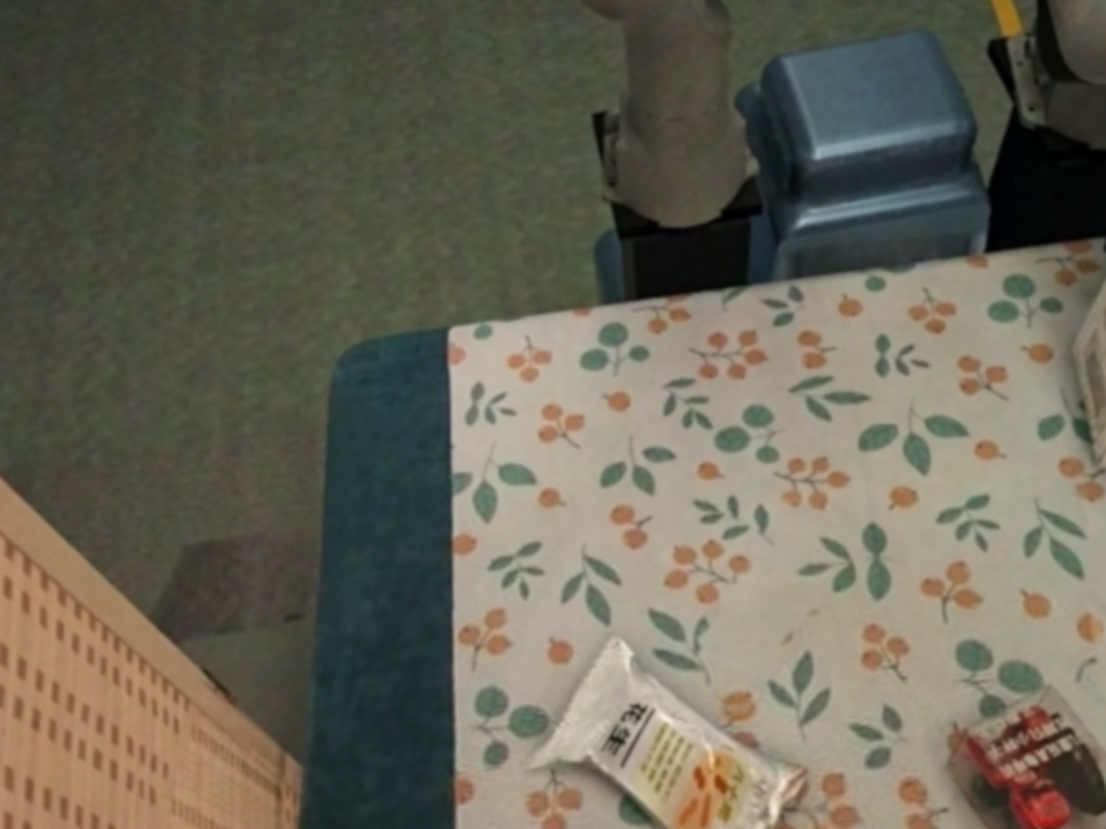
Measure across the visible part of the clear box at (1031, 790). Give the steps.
Actual size ≈ 11.6 cm
Opposite edges: (983, 824), (1098, 743)
Size in the image = √((1098 - 983)² + (824 - 743)²) = 141 px
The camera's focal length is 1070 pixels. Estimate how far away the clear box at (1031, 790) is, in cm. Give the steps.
Depth = focal length × actual size / size in the image = 1070 × 11.6 / 141 = 88.0 cm
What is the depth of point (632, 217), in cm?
124.4
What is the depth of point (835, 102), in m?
1.279
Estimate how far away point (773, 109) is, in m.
1.318
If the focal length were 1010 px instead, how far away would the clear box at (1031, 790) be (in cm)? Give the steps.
Depth = focal length × actual size / size in the image = 1010 × 11.6 / 141 = 83.1 cm
